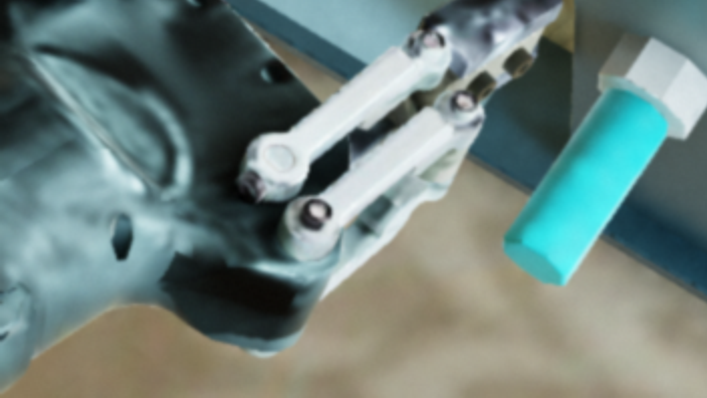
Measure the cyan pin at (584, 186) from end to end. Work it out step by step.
Physical size: about 4.8 cm
Opposite edges: (526, 272), (644, 100)
Size in the image = sqrt((644 - 526)^2 + (272 - 100)^2) = 209 px
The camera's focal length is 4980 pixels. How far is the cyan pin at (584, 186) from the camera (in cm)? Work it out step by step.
Distance from the camera = focal length * physical size / size in the image = 4980 * 4.8 / 209 = 114.4 cm
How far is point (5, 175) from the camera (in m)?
0.834
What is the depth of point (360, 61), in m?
1.284
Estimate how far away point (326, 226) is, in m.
0.856
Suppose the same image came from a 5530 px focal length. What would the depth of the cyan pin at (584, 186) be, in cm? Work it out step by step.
Distance from the camera = focal length * physical size / size in the image = 5530 * 4.8 / 209 = 127.0 cm
